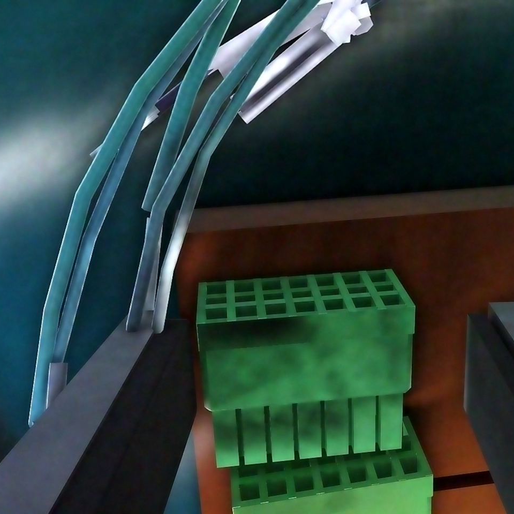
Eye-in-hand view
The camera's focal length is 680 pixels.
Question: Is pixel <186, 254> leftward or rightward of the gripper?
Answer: left

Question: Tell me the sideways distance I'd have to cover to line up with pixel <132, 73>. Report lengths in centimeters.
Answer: 3 to the left

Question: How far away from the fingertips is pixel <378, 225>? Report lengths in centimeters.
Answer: 2

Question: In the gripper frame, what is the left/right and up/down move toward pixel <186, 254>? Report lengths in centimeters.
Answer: 2 to the left, 1 up

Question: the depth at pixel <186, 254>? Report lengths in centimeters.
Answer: 9

